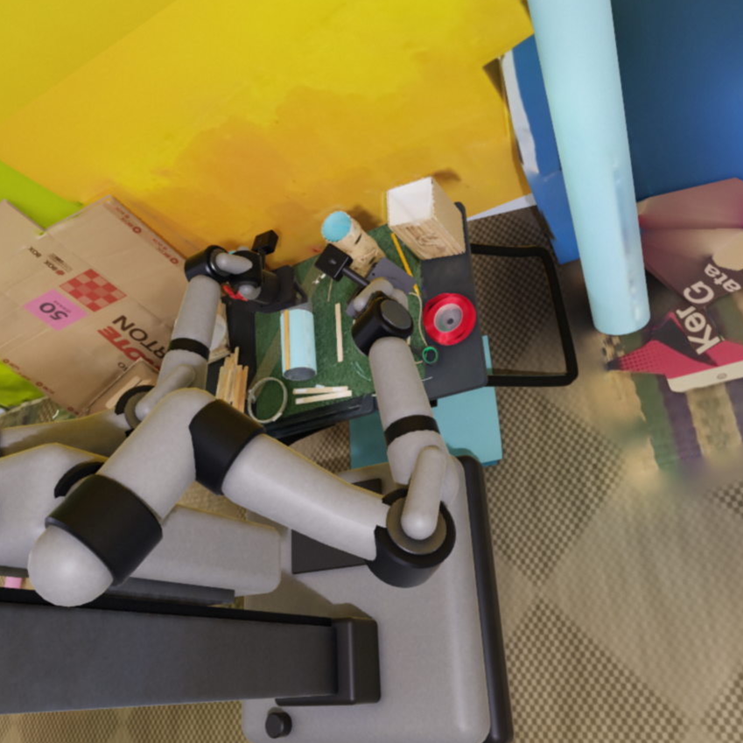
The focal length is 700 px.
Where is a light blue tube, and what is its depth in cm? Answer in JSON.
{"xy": [296, 330], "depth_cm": 138.2}
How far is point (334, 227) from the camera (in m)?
1.356
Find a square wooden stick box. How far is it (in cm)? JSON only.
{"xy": [436, 214], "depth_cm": 120.5}
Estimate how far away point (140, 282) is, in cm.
165.5
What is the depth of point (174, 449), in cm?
70.6
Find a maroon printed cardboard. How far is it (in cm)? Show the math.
Position in the image: (709, 259)
Endpoints: (717, 182), (739, 289)
Size in pixels = sqrt((739 - 717)**2 + (289 - 182)**2) = 109 px
Actual size ~ 19.6 cm
Distance = focal length * actual size / size in pixels = 700 * 19.6 / 109 = 125.9 cm
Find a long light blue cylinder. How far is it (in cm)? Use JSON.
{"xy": [590, 164], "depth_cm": 108.1}
